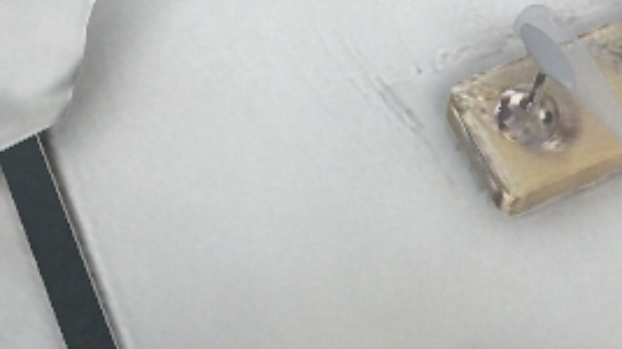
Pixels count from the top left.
Operator: Depth reading at point (481, 101)?
A. 0.143 m B. 0.229 m
Robot: B.
Operator: i need the depth for point (553, 105)
A. 0.160 m B. 0.225 m
Robot: B.
Operator: what is distance of point (38, 68) to the camera
A. 0.221 m B. 0.108 m C. 0.052 m
Robot: A.
